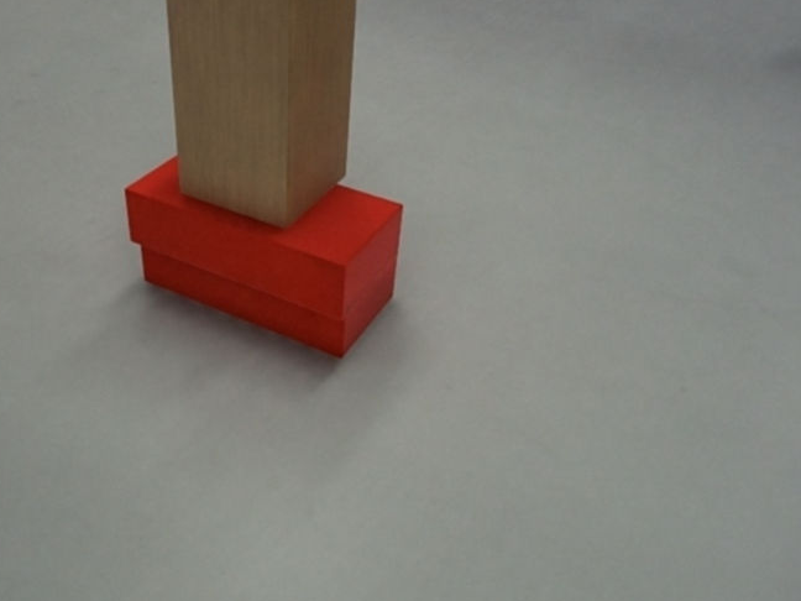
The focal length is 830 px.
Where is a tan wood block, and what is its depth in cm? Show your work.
Position in the image: (284, 149)
Edges: (171, 71), (351, 71)
Apparent size = 351 − 171 = 180 px
Real size ≈ 3.4 cm
Distance = focal length × real size ÷ apparent size = 830 × 3.4 ÷ 180 = 15.7 cm
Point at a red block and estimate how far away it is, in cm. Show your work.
Position in the image: (310, 273)
Edges: (128, 186), (387, 267)
Apparent size = √((387 − 128)² + (267 − 186)²) = 271 px
Real size ≈ 5.5 cm
Distance = focal length × real size ÷ apparent size = 830 × 5.5 ÷ 271 = 16.8 cm
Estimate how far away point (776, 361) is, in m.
0.175
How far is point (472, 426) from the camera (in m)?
0.156
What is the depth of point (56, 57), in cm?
28.8
